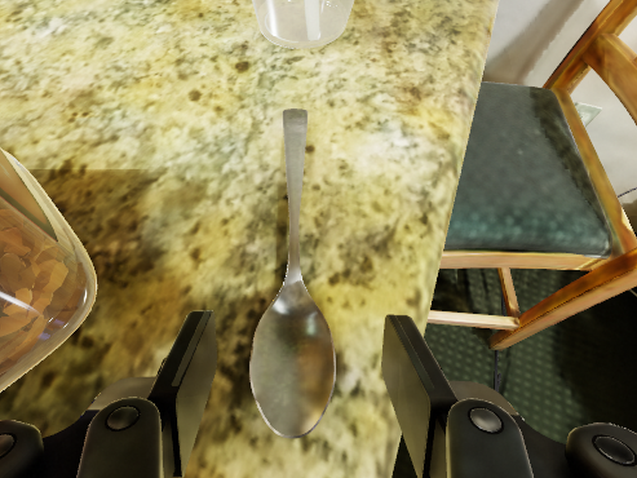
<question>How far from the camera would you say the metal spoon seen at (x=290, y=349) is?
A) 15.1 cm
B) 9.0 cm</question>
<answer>A</answer>
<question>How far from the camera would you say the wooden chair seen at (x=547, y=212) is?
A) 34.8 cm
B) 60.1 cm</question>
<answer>B</answer>
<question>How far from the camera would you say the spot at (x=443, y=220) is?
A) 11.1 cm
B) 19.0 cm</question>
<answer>B</answer>
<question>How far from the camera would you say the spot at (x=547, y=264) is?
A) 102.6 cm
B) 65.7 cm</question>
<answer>B</answer>
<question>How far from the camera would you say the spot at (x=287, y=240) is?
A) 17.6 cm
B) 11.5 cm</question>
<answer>A</answer>
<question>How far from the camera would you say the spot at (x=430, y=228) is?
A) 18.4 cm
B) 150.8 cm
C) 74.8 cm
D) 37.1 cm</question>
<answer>A</answer>
